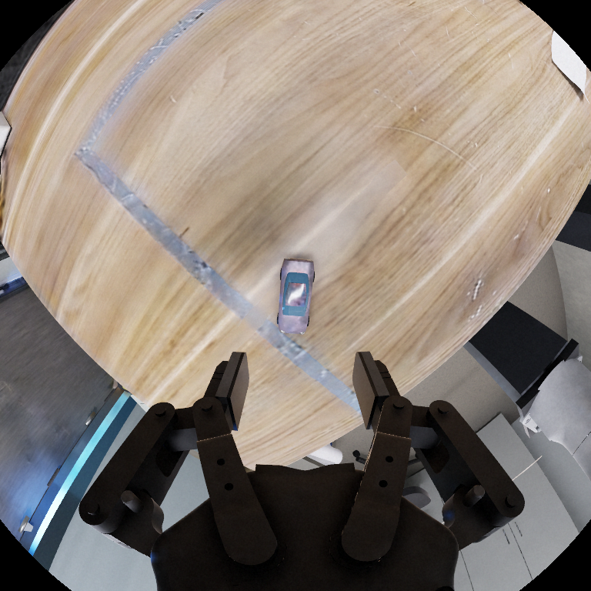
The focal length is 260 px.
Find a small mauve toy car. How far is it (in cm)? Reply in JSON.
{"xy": [298, 314], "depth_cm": 22.4}
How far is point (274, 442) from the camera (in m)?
0.311
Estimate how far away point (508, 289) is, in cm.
23.3
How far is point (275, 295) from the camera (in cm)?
23.3
